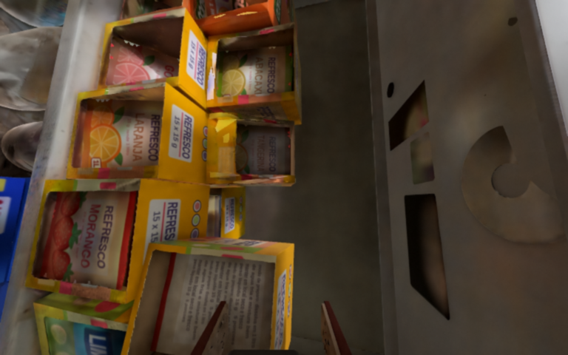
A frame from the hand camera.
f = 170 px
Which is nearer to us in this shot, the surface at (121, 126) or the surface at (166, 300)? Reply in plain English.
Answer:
The surface at (166, 300) is in front.
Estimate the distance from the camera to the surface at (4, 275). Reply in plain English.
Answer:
11.3 inches, roughly.
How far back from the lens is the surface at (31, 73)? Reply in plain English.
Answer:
It's about 11.9 inches away.
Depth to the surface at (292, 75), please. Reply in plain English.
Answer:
Around 9.1 inches.
